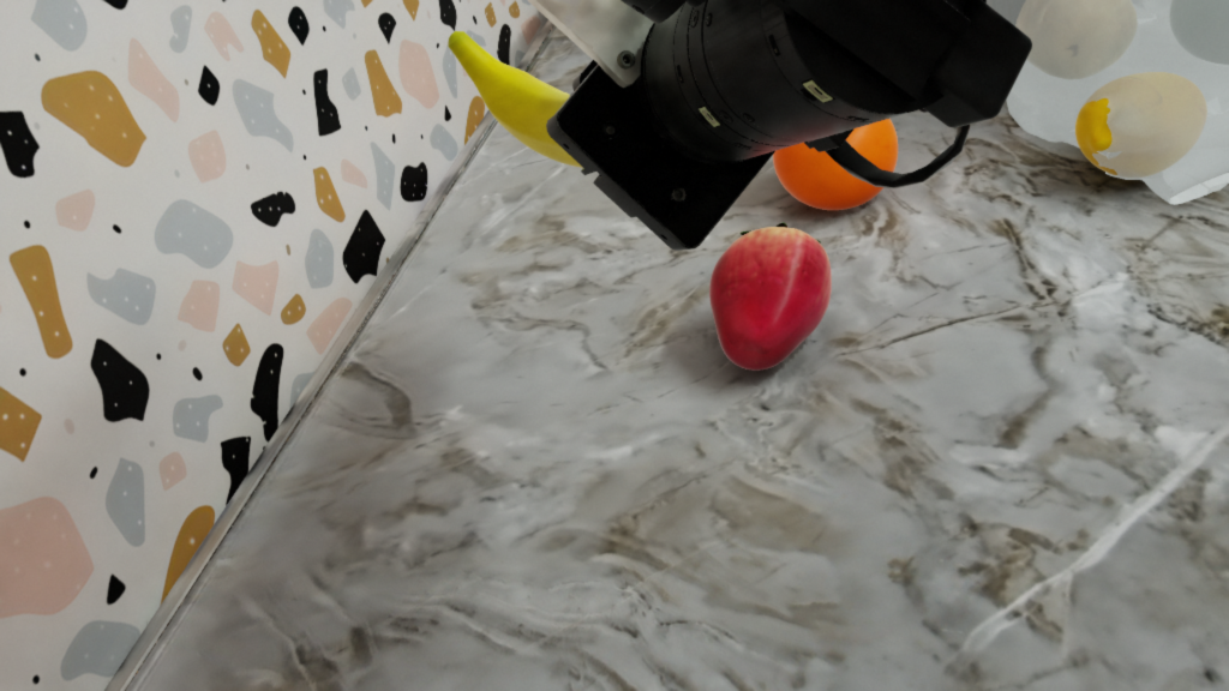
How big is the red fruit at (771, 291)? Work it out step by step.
Actual size ≈ 6.7 cm
Opposite edges: (756, 229), (787, 356)
Size in pixels = √((787 − 756)² + (356 − 229)²) = 131 px
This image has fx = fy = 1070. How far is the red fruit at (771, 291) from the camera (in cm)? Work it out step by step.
Depth = focal length × actual size ÷ size in pixels = 1070 × 6.7 ÷ 131 = 54.7 cm
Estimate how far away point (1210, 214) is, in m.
0.540
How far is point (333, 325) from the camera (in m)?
0.691
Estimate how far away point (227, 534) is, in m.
0.519
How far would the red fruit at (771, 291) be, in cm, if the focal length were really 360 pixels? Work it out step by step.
Depth = focal length × actual size ÷ size in pixels = 360 × 6.7 ÷ 131 = 18.4 cm
